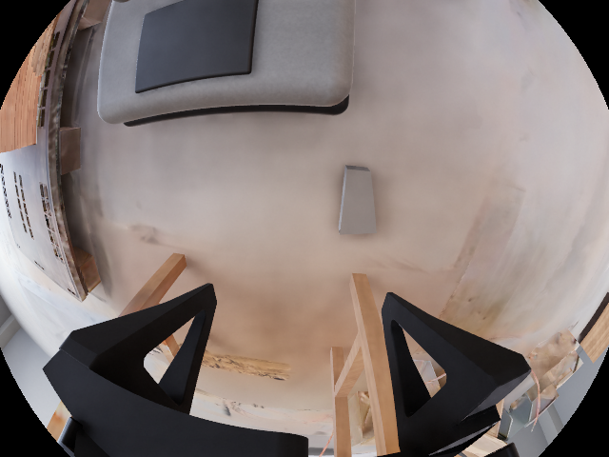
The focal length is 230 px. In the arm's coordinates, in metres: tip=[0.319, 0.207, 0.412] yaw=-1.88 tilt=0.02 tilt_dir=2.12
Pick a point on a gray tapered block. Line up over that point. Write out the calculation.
Gray tapered block: pixel (359, 195)
Spot straight below the gripper: (309, 166)
Offset right in the image ≈ 0.109 m
Offset up in the image ≈ -0.048 m
Image right, in the arm's axes = (cos(yaw), sin(yaw)) = (cos(-1.88), sin(-1.88)) = (-0.304, -0.953)
Image up, in the arm's axes = (-sin(yaw), cos(yaw)) = (0.953, -0.304)
Move = offset right * image right + offset up * image up = 0.109 * (-0.304, -0.953) + (-0.048) * (0.953, -0.304) = (-0.079, -0.089) m
Goal = tip + move = (0.319, 0.207) + (-0.079, -0.089) = (0.240, 0.118) m
Distance to move = sqrt((-0.079)^2 + (-0.089)^2) = 0.119 m
Lined up to begin with (within 0.02 m)? 0.119 >= 0.02, so no
